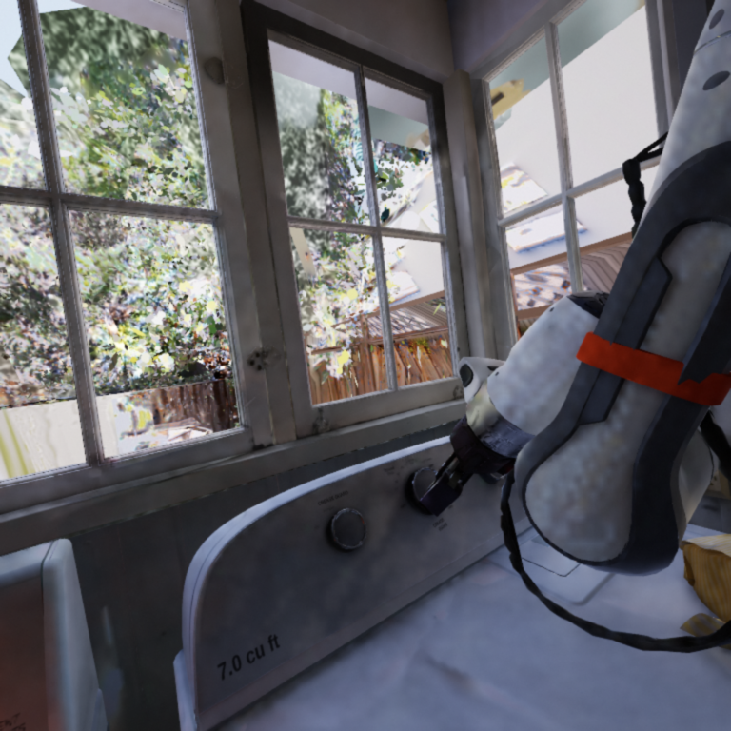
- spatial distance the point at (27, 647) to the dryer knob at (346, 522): 32 centimetres
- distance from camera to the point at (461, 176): 102 centimetres
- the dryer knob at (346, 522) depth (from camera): 47 centimetres
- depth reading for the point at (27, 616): 31 centimetres
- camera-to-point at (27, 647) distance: 30 centimetres
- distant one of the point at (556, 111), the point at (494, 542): The point at (556, 111)
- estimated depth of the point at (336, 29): 82 centimetres
